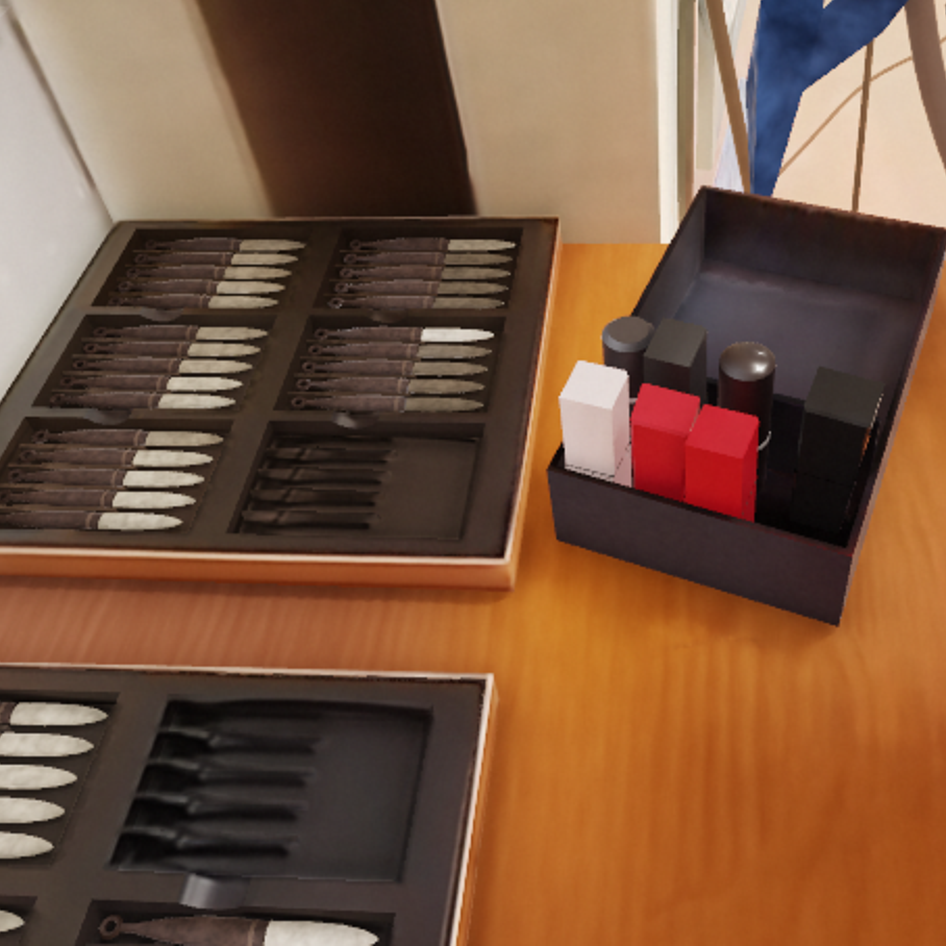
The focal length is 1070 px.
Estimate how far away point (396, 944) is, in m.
0.318
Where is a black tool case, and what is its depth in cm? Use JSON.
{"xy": [465, 528], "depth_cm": 42.3}
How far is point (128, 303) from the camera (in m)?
0.539
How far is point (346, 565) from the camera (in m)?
0.420
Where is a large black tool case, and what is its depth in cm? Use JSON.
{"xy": [269, 822], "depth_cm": 35.6}
